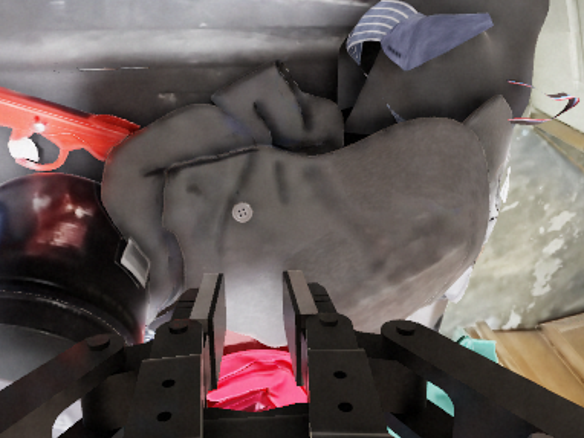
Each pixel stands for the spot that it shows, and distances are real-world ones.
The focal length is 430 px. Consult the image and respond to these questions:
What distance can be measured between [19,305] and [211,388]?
11.4 cm

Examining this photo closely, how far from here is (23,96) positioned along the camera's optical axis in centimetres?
23.0

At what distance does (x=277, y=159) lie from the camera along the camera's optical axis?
0.24m

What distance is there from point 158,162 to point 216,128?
0.129 ft

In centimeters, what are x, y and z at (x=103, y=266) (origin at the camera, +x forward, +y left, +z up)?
(22.4, 10.1, -2.4)

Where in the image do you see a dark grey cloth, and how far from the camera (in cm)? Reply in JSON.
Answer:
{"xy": [363, 229], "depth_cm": 24.9}

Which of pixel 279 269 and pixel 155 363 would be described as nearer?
pixel 155 363

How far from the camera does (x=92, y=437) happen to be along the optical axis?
10.2 centimetres

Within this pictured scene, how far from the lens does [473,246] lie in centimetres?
25.2

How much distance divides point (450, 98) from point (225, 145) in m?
0.14

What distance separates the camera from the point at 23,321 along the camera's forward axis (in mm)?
180

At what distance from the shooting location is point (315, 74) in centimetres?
26.2

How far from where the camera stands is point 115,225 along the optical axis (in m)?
0.24

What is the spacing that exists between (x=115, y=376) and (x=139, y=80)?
0.19 meters

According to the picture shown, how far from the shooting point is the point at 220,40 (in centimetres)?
24.1

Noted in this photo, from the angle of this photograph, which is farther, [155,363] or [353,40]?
[353,40]

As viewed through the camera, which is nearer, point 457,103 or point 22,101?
point 22,101

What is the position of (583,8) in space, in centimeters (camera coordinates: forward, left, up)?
(109.1, -73.1, 53.6)
